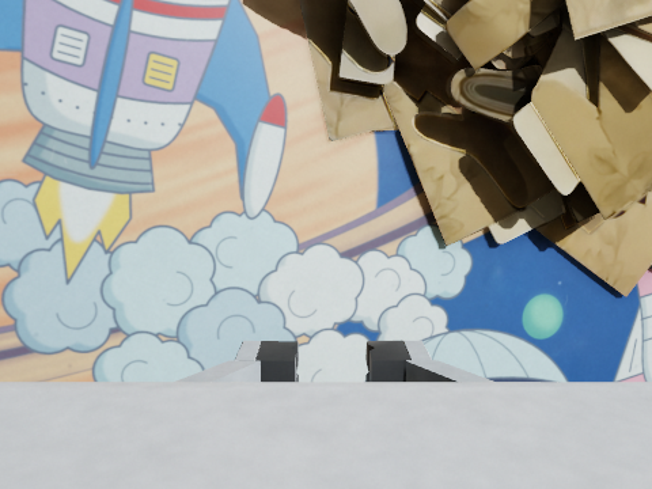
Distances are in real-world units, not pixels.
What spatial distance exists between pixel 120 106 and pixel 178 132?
0.074 feet

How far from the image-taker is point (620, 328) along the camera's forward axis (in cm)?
26.0

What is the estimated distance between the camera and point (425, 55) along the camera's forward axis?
0.222m

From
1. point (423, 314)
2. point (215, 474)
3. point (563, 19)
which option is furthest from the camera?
point (423, 314)

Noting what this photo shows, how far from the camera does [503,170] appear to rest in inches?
9.20

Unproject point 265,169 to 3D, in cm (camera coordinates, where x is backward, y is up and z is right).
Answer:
(-21.4, 3.0, -2.4)

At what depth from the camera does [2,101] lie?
191 mm

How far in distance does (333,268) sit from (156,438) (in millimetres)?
153

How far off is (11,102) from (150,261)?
0.074m

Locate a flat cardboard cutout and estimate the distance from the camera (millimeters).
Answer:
(376, 12), 196 millimeters

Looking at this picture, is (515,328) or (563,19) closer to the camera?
(563,19)

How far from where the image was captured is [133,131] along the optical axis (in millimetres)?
202

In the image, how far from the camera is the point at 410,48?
0.723 ft

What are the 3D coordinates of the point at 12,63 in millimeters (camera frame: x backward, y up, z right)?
(-190, 64, -110)

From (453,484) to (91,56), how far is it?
191mm

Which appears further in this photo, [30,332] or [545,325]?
[545,325]

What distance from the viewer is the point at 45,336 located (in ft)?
0.663

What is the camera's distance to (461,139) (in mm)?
228
